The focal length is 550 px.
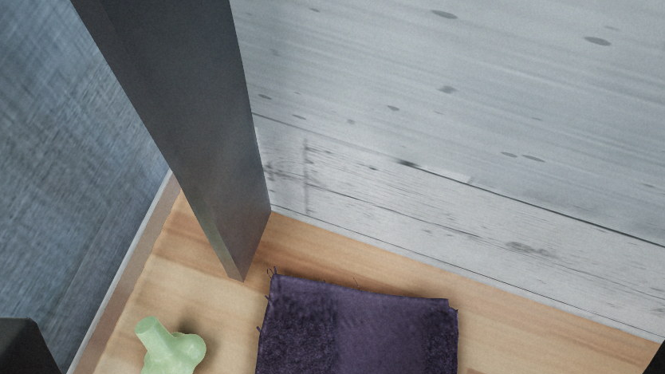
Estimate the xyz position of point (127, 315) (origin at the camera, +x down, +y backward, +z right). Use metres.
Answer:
(0.072, -0.305, -0.116)

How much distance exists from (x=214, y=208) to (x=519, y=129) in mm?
107

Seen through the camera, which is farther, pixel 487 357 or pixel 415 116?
pixel 487 357

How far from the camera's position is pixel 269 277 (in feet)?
1.035

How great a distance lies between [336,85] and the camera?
17.9 cm

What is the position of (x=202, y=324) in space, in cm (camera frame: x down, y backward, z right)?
(7.7, -30.4, -7.3)

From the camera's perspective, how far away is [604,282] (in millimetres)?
255

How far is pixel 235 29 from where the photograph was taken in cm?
16.9

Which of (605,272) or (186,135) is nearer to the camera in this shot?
(186,135)

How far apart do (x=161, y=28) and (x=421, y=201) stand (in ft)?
0.496

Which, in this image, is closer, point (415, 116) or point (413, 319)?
point (415, 116)

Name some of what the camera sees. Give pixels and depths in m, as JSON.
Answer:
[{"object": "green vegetable", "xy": [178, 360], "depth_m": 0.272}]

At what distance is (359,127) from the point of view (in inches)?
7.87

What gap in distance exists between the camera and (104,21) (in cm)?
9.6

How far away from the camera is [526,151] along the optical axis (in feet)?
0.582

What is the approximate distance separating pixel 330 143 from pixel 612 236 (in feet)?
0.370

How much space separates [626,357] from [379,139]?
20.7 cm

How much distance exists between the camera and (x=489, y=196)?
0.215 meters
